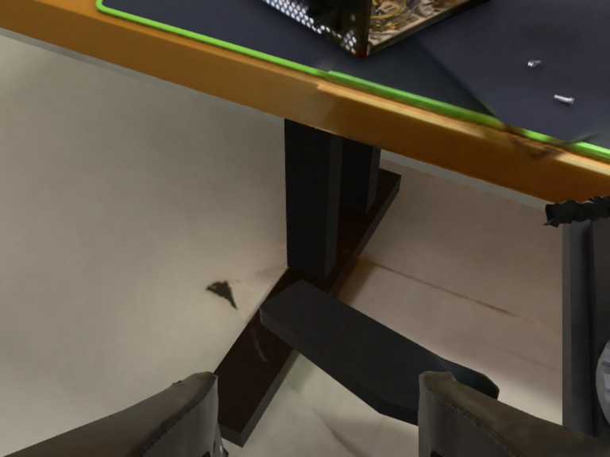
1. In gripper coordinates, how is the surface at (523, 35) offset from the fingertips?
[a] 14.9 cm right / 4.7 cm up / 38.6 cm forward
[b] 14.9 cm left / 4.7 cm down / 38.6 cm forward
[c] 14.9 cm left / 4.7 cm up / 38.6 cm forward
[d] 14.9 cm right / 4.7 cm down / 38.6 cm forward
[a] 14.9 cm right / 4.7 cm up / 38.6 cm forward
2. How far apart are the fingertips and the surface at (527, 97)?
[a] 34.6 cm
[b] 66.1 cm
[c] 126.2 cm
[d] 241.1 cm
[a] 34.6 cm
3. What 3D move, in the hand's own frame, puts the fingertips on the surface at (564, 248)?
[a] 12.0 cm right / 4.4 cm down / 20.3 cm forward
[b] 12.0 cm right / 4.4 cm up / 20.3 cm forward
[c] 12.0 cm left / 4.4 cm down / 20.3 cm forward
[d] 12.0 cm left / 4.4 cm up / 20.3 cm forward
[a] 12.0 cm right / 4.4 cm down / 20.3 cm forward
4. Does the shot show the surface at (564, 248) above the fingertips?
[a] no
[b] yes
[b] yes
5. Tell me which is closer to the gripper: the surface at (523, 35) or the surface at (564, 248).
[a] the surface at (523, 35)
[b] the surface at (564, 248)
[b] the surface at (564, 248)
